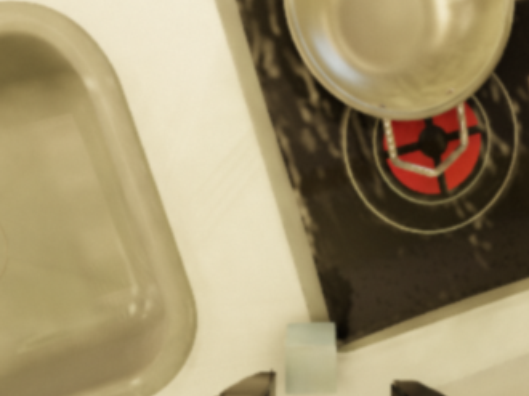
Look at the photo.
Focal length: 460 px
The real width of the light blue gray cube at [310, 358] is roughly two centimetres.
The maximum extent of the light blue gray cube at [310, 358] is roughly three centimetres.
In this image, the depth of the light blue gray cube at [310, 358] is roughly twenty centimetres.
